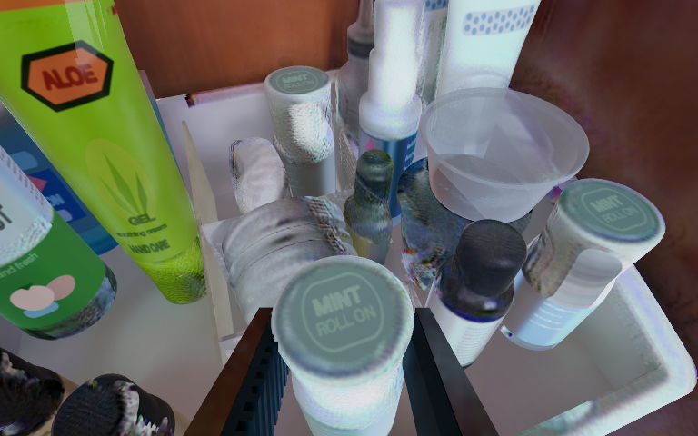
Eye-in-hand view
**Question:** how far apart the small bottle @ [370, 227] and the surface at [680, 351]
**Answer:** About 12.3 centimeters, straight-line.

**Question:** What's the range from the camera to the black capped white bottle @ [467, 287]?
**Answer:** About 11.9 centimeters from the camera.

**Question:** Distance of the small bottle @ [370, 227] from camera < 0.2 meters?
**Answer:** Yes.

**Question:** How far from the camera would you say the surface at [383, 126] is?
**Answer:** Maybe 16.1 centimeters.

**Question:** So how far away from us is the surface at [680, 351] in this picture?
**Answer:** The camera is 13.5 centimeters from the surface at [680, 351].

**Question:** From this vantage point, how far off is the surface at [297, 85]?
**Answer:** That's 17.1 centimeters.

